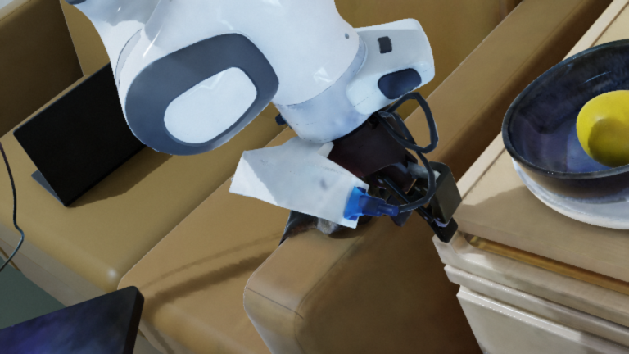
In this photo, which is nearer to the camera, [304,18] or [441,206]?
[304,18]

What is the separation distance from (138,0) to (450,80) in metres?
0.514

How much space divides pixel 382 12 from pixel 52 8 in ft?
4.149

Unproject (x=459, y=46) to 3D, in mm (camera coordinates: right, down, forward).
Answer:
(214, -193, 1193)

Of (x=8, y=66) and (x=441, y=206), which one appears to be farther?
(x=8, y=66)

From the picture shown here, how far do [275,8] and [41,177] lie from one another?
1.396m

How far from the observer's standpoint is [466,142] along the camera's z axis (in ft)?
3.098

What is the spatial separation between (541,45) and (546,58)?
0.69 inches

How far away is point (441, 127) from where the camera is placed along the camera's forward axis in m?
0.963

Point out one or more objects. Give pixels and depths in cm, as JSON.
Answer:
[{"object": "black laptop", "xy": [101, 142], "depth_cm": 166.3}]

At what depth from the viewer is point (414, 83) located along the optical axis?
24.18 inches

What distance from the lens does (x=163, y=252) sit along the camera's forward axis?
1.427 meters

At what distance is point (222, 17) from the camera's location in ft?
1.808

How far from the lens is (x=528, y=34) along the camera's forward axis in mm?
1045

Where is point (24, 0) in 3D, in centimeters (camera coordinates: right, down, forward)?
(-78.7, -48.0, 219.4)

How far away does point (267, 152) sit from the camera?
0.663m

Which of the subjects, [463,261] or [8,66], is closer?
[463,261]

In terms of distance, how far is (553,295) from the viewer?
2.357ft
